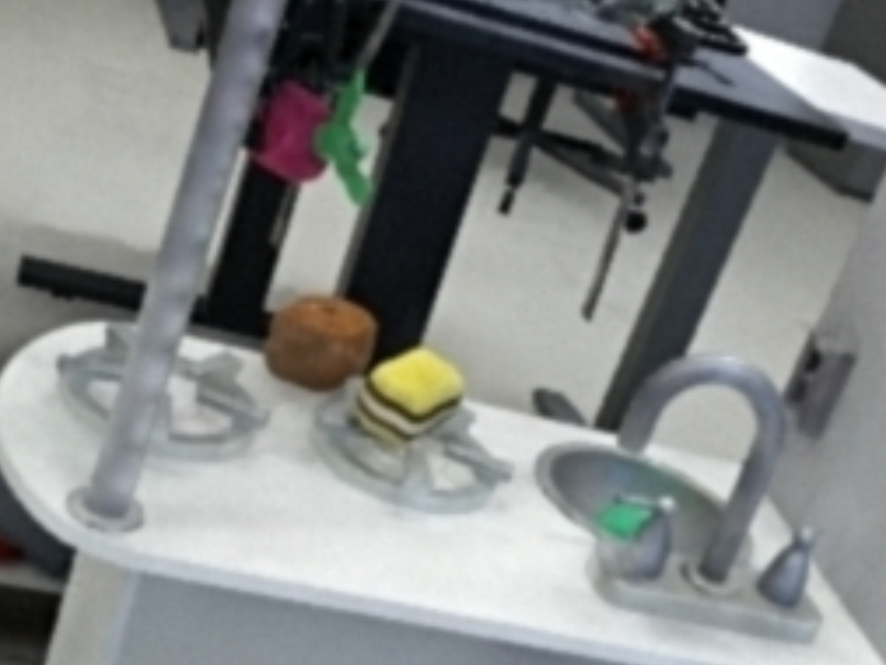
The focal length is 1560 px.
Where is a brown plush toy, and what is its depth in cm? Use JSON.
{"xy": [341, 348], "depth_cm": 108.3}
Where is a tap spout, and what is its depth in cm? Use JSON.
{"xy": [775, 418], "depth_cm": 95.2}
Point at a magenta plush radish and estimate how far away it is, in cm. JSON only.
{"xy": [309, 127], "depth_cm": 94.1}
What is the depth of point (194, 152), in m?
0.790
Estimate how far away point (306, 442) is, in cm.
103.8
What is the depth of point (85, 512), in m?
0.865
